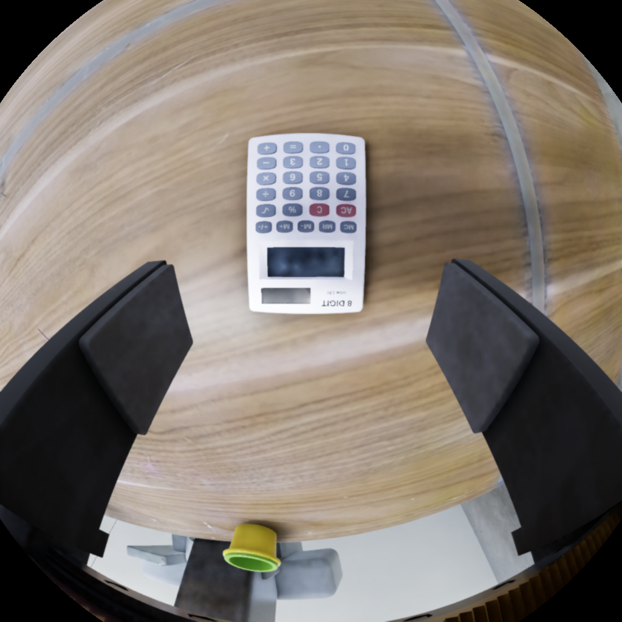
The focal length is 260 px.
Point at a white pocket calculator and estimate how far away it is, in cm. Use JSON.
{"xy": [299, 246], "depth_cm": 11.5}
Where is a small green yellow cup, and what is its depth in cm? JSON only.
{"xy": [233, 560], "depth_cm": 15.8}
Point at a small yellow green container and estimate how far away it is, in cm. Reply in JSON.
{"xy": [243, 542], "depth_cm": 16.1}
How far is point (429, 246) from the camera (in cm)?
12.1
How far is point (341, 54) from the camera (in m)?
0.092
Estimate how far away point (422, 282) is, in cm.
12.6
